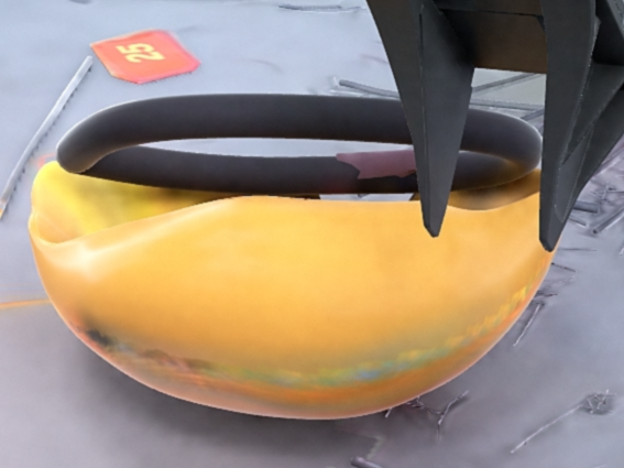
The z-distance from the camera to the orange tag near (155, 63) is 1429 millimetres.
In this image, the depth of the yellow-orange hard hat near (198, 298) is roughly 986 millimetres.
Between the point at (302, 348) and the long thin tube near (9, 189), the one lying at greater depth is the long thin tube near (9, 189).
From the lens, the point at (524, 173) is about 1098 millimetres away.
The estimated depth of the point at (109, 160) from the camera is 1124 millimetres.
Weighing the point at (20, 3) against the point at (63, 380) for camera distance, the nearer is the point at (63, 380).
The distance between the camera and the point at (3, 304) comes out to 1184 millimetres.
From the lens, the point at (513, 289) is about 1032 millimetres away.
